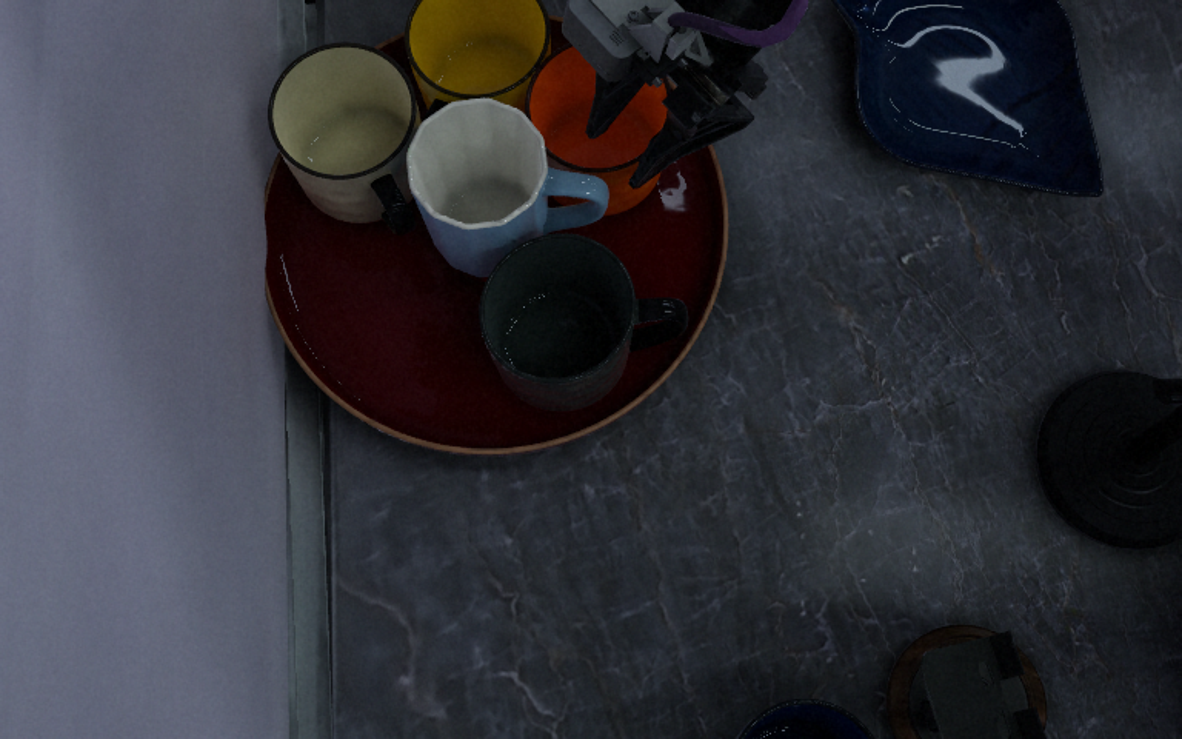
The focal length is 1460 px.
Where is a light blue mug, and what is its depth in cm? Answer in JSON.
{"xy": [502, 179], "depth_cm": 95.4}
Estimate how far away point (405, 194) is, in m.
0.94
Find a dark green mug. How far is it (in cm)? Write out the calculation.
Location: (531, 313)
Opposite edges: (515, 246), (621, 376)
Span in pixels = √((621 - 515)² + (376 - 246)²) = 168 px
Actual span ≈ 10.5 cm
Distance = focal length × actual span / span in pixels = 1460 × 10.5 / 168 = 91.2 cm
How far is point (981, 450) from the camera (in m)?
0.92
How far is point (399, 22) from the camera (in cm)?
100.8
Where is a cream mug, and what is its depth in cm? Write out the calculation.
Location: (322, 102)
Opposite edges: (338, 220), (349, 41)
Span in pixels = √((349 - 338)² + (220 - 41)²) = 179 px
Actual span ≈ 11.5 cm
Distance = focal length × actual span / span in pixels = 1460 × 11.5 / 179 = 93.8 cm
